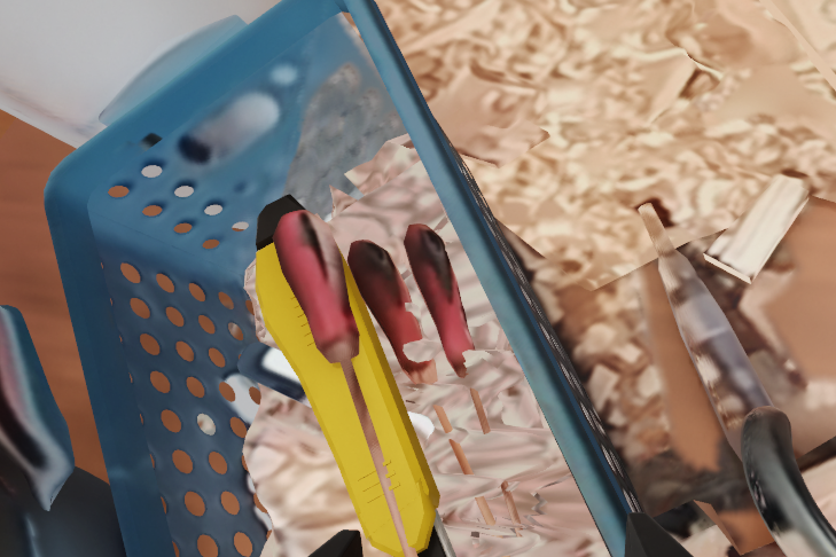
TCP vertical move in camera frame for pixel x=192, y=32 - up
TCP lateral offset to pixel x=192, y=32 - left 10.3 cm
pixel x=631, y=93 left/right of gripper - right
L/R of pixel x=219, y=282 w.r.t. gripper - left
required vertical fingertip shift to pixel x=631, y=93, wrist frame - up 3.5 cm
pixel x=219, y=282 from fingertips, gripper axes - left 12.4 cm; down 3.8 cm; forward 21.2 cm
